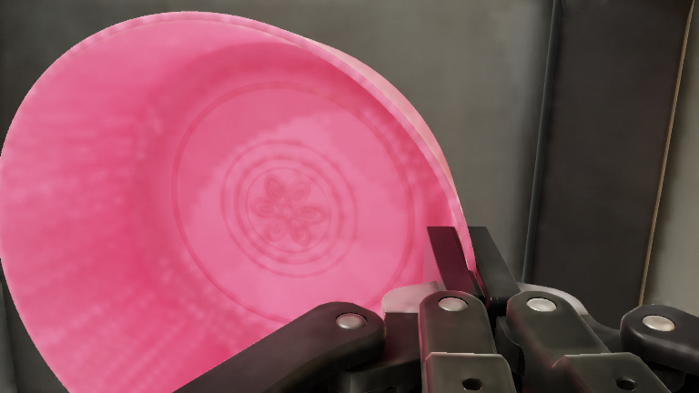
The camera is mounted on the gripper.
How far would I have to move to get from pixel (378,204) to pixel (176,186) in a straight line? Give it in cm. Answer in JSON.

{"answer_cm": 6.2}

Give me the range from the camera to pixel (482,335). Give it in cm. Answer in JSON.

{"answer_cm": 11.5}

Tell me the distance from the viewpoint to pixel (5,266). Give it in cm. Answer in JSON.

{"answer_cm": 17.8}

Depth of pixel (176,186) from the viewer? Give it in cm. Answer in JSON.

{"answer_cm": 21.2}

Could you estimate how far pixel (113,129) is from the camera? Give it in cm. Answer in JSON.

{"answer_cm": 19.3}

